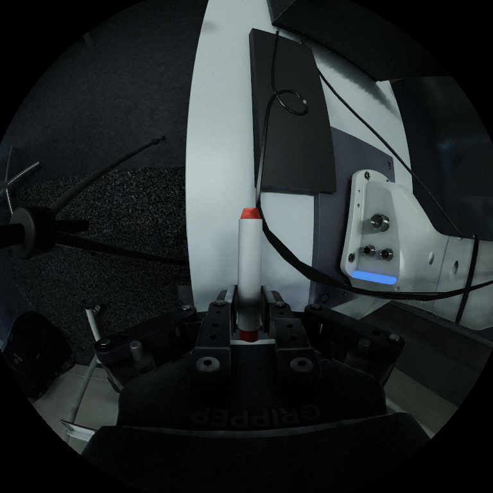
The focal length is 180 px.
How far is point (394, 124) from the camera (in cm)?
31.5
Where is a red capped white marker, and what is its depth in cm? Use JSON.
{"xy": [250, 314], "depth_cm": 13.3}
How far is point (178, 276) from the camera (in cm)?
90.1
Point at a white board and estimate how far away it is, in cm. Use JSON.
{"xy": [92, 368], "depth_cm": 52.9}
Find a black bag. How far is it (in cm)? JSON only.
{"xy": [61, 340], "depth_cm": 61.3}
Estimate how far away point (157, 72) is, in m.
0.651
